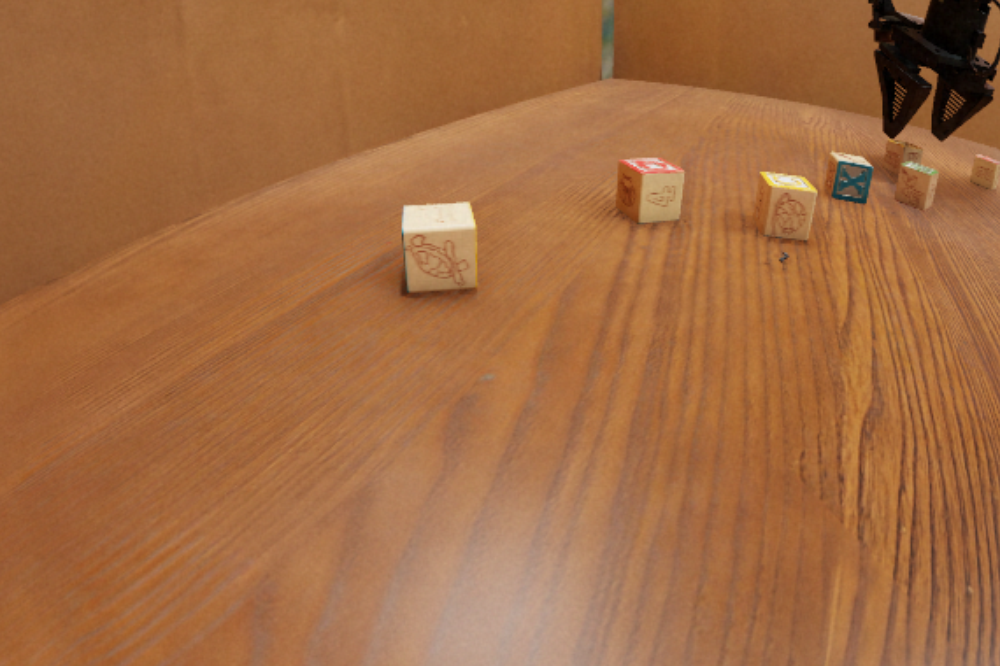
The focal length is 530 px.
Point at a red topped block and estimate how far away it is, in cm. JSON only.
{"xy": [641, 183], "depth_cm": 27.7}
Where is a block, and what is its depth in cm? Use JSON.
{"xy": [435, 258], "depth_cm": 21.5}
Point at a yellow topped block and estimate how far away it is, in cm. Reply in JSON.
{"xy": [790, 218], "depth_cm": 26.0}
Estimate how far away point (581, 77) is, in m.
0.882
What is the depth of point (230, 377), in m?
0.170
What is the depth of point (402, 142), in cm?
48.7
